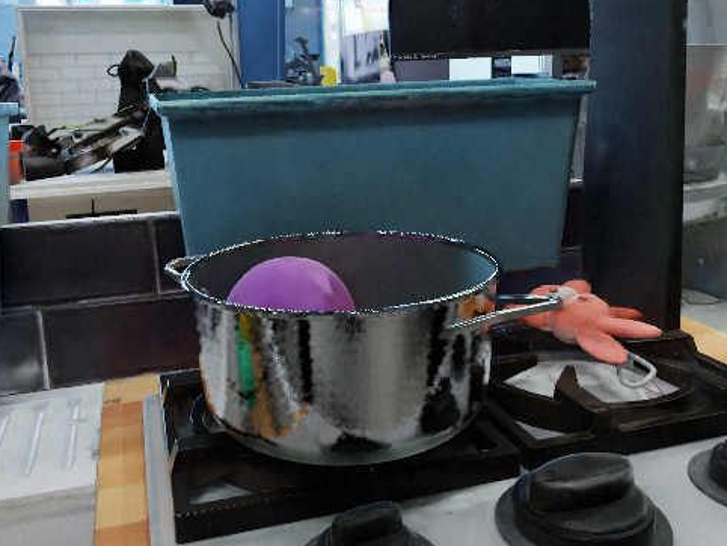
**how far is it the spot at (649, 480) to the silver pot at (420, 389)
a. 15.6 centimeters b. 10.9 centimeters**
b. 10.9 centimeters

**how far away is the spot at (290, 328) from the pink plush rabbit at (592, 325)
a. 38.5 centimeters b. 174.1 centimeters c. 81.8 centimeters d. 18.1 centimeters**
d. 18.1 centimeters

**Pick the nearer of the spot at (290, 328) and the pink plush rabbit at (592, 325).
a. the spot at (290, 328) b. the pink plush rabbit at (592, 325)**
a. the spot at (290, 328)

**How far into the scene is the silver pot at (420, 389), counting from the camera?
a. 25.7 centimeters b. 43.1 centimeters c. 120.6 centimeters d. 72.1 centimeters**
a. 25.7 centimeters

